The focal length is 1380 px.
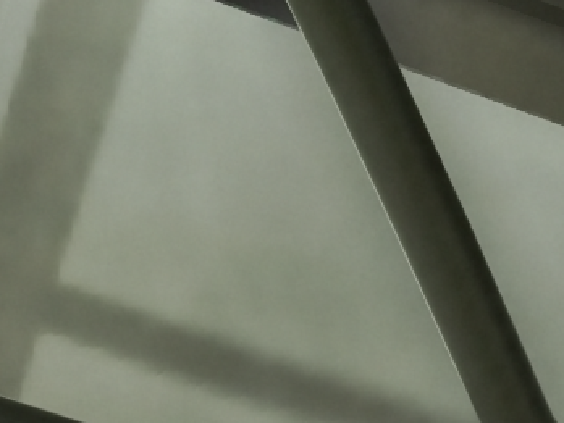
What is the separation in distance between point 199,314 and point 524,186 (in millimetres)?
46

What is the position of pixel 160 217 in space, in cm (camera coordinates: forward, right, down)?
(18.2, -1.6, 0.1)

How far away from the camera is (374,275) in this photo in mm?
183

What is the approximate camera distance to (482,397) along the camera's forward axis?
13.5 centimetres

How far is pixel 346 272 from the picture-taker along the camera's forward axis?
7.19 inches

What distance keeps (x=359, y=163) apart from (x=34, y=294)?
0.047m

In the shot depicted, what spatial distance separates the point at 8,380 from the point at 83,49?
0.046 meters

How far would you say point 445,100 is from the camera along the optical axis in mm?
178

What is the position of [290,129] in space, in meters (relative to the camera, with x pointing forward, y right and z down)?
(0.180, 0.001, -0.011)

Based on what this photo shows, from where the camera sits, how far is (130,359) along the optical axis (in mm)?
186

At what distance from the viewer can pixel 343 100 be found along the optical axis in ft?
0.431

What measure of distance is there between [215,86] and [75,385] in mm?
45

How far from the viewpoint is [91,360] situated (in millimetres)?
187

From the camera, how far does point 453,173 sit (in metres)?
0.180

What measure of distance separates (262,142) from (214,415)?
0.125 ft

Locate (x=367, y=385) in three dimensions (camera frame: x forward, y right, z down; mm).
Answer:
(185, 12, 23)

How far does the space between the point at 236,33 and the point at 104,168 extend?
25 mm

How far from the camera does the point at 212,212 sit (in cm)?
18.2
